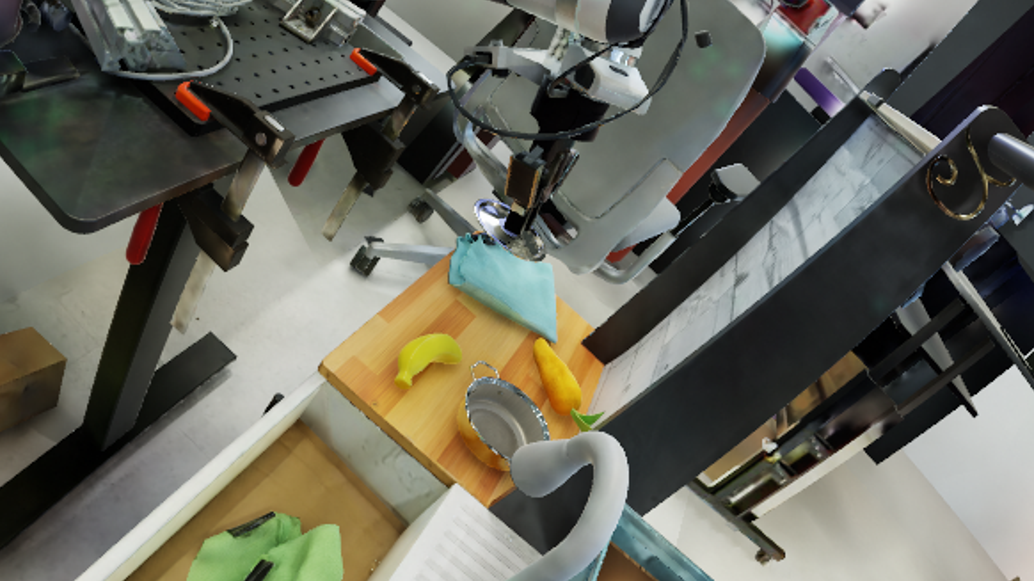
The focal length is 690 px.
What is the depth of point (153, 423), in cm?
104.8
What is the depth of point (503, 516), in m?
0.597
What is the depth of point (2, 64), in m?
0.380
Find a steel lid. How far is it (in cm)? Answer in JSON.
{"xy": [517, 246], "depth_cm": 75.0}
